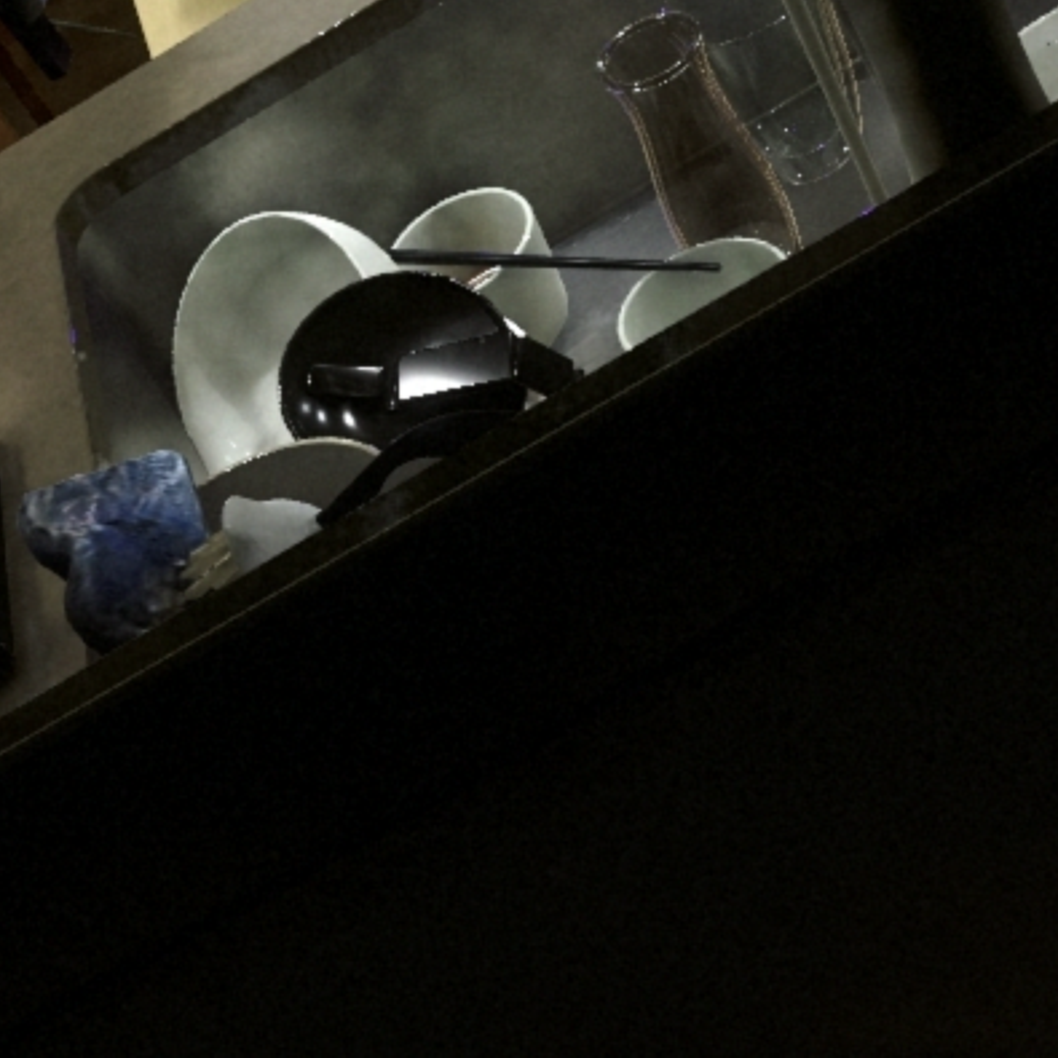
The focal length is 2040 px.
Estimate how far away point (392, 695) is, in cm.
62.3
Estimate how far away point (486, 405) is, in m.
0.793
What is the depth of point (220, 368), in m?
1.149
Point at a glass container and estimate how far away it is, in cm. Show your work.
Pixel: (678, 145)
Edges: (651, 169), (741, 124)
Size in pixels = √((741 - 651)² + (169 - 124)²) = 101 px
Physical size ≈ 5.0 cm
Distance from the camera = focal length · physical size / size in pixels = 2040 · 5.0 / 101 = 101.0 cm
